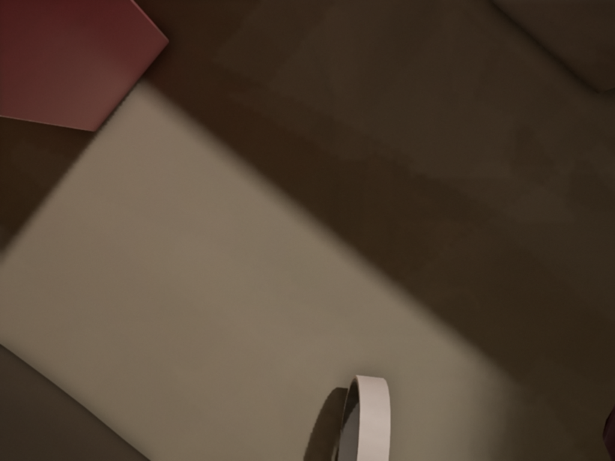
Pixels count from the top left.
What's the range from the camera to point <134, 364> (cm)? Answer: 31.7cm.
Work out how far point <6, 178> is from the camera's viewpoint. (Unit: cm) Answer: 30.6cm.
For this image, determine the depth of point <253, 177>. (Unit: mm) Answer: 311mm.
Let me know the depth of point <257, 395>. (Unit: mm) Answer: 321mm.
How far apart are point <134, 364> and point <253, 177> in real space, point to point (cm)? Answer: 10.0cm.
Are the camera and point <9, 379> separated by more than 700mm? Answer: No.
